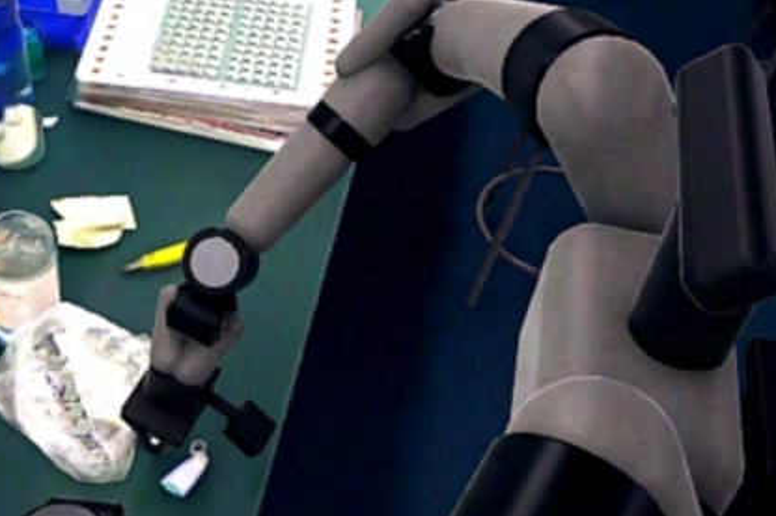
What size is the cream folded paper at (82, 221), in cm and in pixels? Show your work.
True size: about 10.3 cm
Endpoints: (54, 223), (134, 220)
Size in the image = sqrt((134 - 54)^2 + (223 - 220)^2) = 80 px
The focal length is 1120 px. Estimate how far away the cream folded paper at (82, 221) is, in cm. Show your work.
Depth = focal length * true size / size in the image = 1120 * 10.3 / 80 = 144.2 cm
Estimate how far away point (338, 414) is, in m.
2.180
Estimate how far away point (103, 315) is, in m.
1.335
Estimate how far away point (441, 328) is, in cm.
235.3
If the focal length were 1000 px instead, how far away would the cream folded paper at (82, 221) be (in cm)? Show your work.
Depth = focal length * true size / size in the image = 1000 * 10.3 / 80 = 128.8 cm
